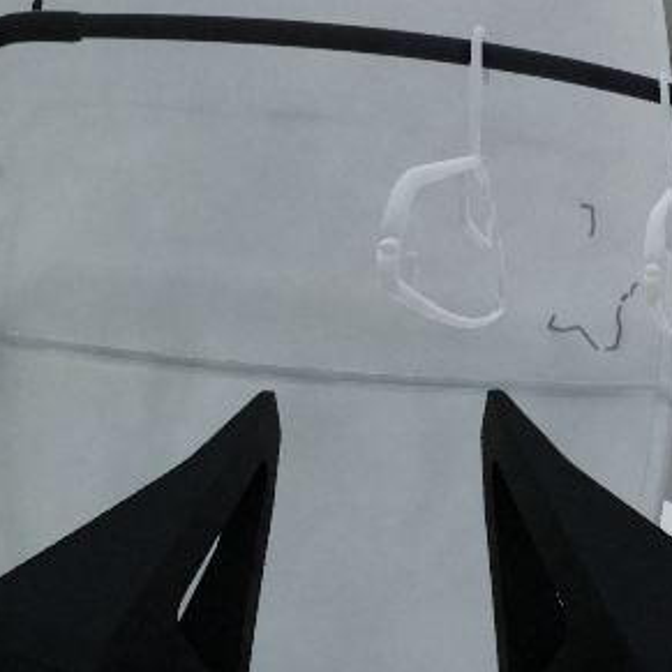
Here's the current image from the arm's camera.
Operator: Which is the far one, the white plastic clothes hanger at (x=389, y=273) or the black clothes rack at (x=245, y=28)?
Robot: The black clothes rack.
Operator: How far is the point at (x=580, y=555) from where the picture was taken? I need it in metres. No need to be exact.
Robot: 0.06 m.
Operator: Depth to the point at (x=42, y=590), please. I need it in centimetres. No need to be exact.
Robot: 6 cm.
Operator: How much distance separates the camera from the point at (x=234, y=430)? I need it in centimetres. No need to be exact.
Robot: 10 cm.
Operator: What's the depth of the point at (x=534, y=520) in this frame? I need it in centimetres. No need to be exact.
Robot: 8 cm.
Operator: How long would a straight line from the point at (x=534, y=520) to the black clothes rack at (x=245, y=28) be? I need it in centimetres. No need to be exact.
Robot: 35 cm.
